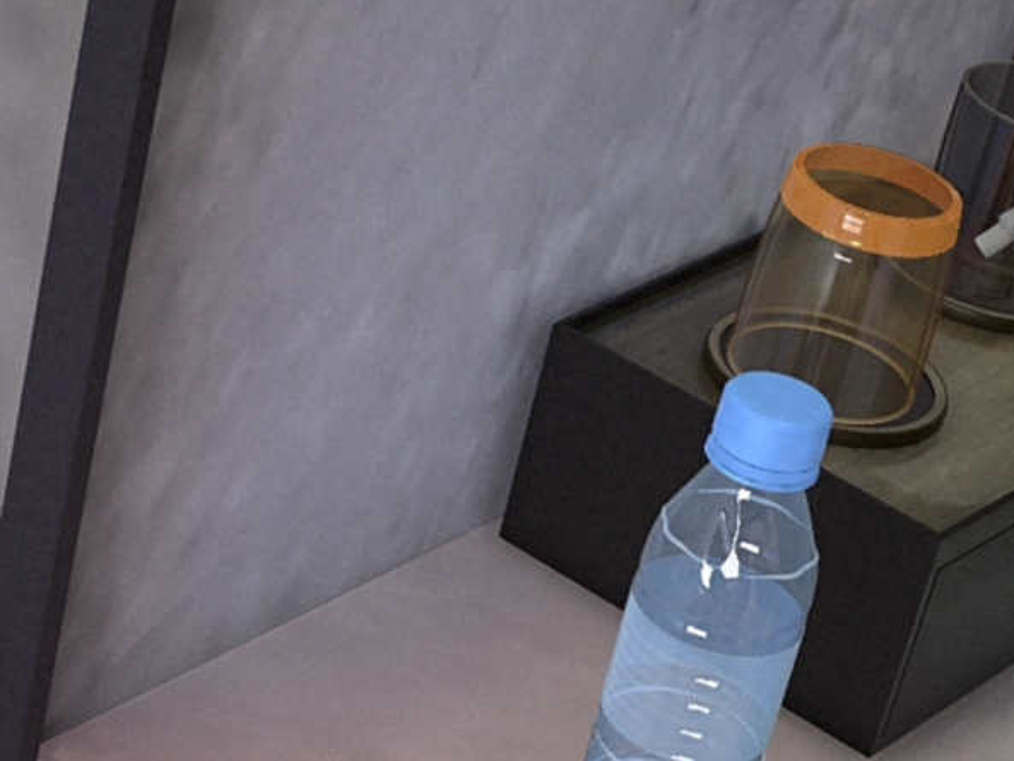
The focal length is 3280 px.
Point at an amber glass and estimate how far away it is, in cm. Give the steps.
Pixel: (855, 253)
Edge pixels: (756, 252), (940, 311)
Span in pixels = √((940 - 756)² + (311 - 252)²) = 193 px
Physical span ≈ 6.9 cm
Distance = focal length × physical span / span in pixels = 3280 × 6.9 / 193 = 117.3 cm
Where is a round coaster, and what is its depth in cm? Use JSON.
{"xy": [884, 436], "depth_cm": 117.6}
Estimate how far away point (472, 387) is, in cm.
118.8
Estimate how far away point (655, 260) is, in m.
1.260
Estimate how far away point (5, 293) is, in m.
1.000
